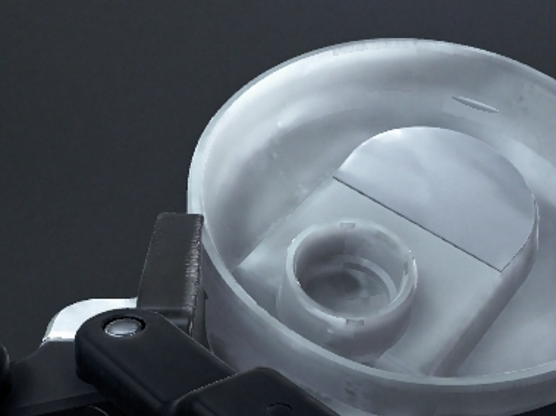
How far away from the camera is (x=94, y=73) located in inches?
10.05

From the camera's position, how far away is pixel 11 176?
0.227 m

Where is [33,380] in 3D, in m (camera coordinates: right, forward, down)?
(-0.030, 0.114, 0.021)

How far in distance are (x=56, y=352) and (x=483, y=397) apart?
2.50 inches

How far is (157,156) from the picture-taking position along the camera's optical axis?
235 mm

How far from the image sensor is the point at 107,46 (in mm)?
264

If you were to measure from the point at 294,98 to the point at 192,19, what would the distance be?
95mm

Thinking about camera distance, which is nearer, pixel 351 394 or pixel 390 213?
pixel 351 394

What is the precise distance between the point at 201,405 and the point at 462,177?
9.9 centimetres

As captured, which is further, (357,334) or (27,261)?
(27,261)

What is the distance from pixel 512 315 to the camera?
0.168 m

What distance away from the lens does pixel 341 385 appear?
142mm

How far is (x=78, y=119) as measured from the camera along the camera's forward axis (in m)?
0.242

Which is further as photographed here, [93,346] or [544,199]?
[544,199]

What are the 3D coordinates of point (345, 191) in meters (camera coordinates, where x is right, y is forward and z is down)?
(0.013, 0.176, -0.003)

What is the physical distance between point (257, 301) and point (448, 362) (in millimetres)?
35

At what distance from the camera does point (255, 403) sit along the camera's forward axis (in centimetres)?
9.3
